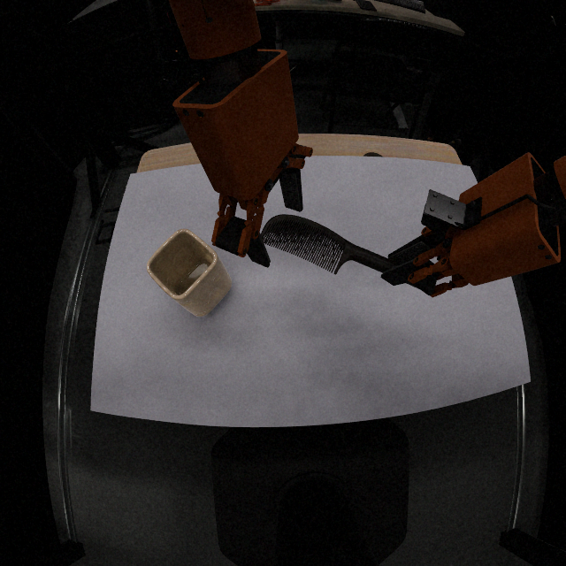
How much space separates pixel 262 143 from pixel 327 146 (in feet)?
1.57

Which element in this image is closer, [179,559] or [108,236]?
[179,559]

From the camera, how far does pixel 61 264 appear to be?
120.2 centimetres

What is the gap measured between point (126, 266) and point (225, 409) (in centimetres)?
31.1

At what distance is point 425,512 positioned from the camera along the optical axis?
0.78 m

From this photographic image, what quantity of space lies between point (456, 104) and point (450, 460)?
1.71 m

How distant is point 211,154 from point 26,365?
128.7 cm

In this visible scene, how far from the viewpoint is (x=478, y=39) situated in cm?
72.2

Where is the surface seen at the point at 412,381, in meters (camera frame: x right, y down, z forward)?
(0.201, 0.153, 0.393)

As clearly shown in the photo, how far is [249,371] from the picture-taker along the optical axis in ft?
1.34

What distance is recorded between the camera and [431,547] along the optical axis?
70.6cm

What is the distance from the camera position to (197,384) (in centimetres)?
40.3

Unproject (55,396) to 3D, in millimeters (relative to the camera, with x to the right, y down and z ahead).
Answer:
(-1080, 539, 970)

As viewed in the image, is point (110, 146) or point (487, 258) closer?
point (487, 258)

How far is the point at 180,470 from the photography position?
2.896 ft

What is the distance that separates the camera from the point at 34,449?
0.73 meters

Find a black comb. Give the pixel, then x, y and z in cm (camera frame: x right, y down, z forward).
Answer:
[279,227], at (-0.4, -6.9, 35.1)

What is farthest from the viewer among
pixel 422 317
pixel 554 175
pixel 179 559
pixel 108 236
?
pixel 108 236

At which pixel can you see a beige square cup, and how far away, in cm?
(179, 271), 43.3 cm
